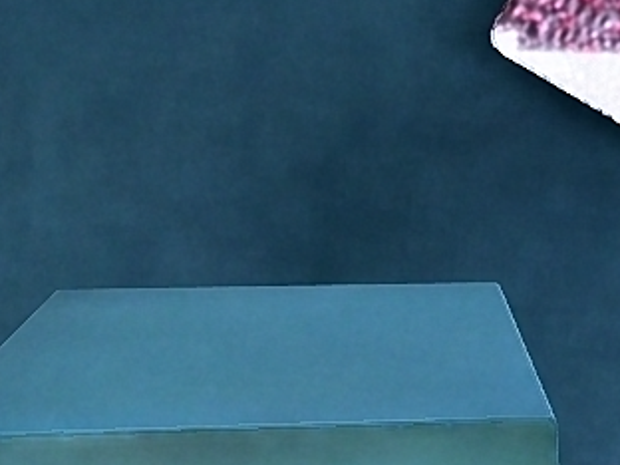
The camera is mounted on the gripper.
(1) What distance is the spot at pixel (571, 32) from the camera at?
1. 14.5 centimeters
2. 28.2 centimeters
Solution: 2.
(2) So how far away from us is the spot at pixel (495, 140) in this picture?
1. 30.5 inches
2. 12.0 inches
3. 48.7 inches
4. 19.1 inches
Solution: 2.
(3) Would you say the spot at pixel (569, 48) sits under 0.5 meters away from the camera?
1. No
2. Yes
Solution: 2.
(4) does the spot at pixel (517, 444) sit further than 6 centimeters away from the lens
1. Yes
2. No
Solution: 1.
